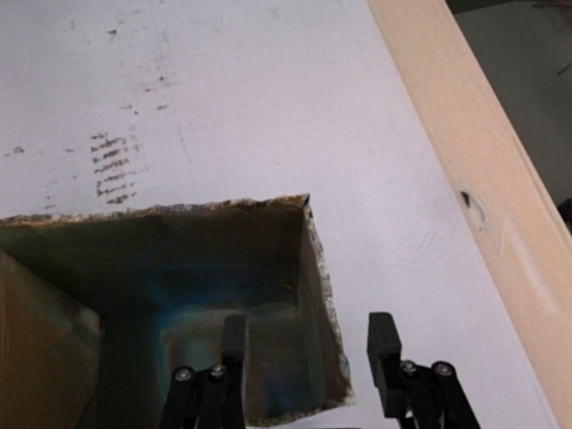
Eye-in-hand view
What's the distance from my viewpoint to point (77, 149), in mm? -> 440
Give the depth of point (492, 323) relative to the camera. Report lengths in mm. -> 379
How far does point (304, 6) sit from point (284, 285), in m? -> 0.290
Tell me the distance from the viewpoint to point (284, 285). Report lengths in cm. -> 36.2
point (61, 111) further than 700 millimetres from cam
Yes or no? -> No
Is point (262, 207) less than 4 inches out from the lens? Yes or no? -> No
